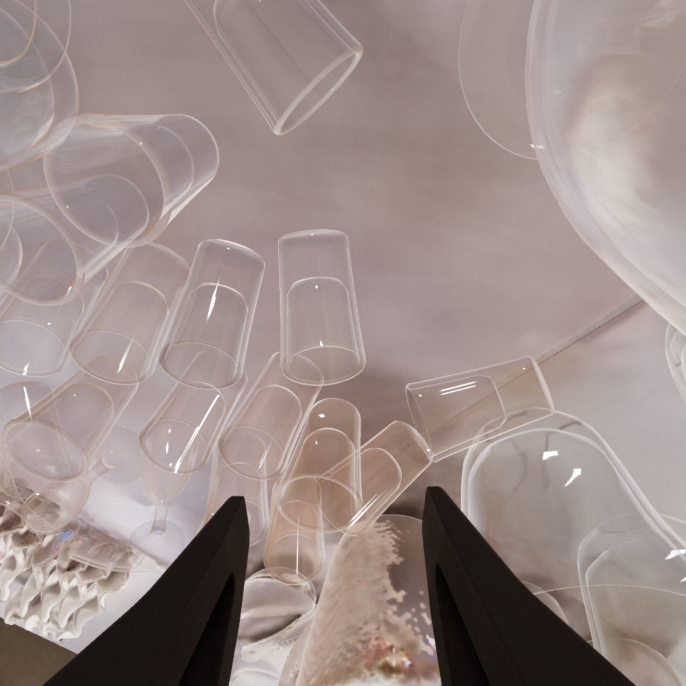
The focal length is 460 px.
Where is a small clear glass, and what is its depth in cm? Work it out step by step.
Position in the image: (309, 313)
Endpoints: (320, 229), (323, 385)
Size in the image = √((323 - 320)² + (385 - 229)²) = 156 px
Physical size ≈ 5.6 cm
Distance = focal length × physical size / size in the image = 460 × 5.6 / 156 = 16.5 cm
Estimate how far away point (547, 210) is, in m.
0.159
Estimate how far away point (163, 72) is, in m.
0.150
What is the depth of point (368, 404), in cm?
21.3
